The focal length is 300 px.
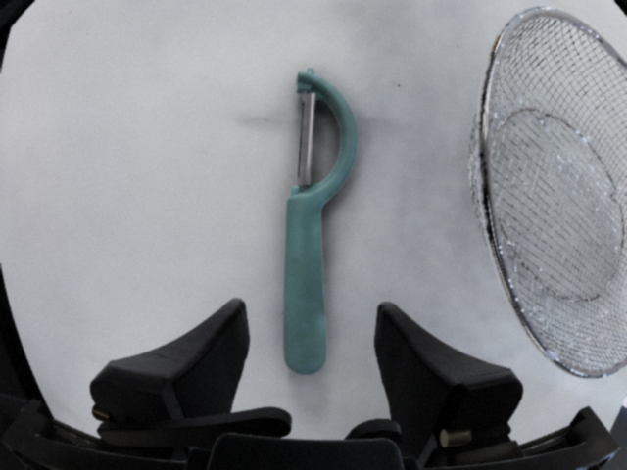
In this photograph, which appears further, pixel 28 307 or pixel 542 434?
pixel 542 434

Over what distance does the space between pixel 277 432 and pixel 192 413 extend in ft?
0.109

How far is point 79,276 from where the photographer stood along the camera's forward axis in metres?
0.150

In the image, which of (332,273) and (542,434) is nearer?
(332,273)

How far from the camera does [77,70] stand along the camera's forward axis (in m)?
0.134

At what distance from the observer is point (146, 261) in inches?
6.08

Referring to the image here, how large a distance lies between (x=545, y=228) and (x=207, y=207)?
23.4cm

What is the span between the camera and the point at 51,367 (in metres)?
0.154

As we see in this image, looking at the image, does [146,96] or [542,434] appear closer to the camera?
[146,96]

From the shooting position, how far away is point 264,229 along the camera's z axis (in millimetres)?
160

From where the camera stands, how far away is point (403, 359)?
0.087 metres

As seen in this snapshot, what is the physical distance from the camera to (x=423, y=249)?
170mm

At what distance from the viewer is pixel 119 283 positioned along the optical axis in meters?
0.154

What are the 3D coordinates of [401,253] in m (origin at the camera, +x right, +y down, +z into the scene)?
(0.051, 0.011, 0.169)

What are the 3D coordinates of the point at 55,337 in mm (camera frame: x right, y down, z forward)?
(-187, 74, 152)

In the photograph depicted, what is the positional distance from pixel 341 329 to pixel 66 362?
0.669 feet

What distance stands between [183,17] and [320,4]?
85 mm
